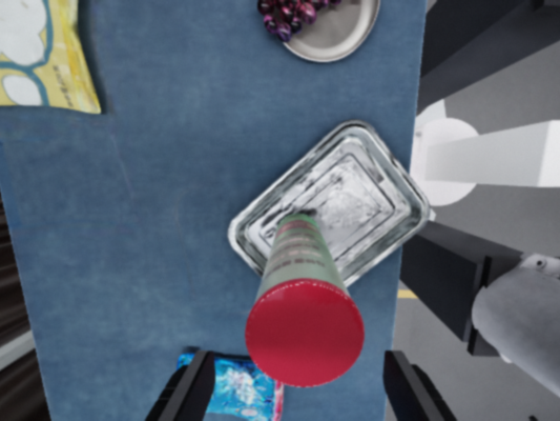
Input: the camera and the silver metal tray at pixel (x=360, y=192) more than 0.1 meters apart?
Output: Yes
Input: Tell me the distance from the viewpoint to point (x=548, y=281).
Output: Approximately 25.1 centimeters
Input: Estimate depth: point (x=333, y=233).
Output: Approximately 31.0 centimeters
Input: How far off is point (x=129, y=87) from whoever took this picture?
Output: Approximately 29.9 centimeters
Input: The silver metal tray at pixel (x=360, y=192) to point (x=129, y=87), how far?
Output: Approximately 34.6 centimeters
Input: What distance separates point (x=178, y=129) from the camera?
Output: Approximately 30.3 centimeters
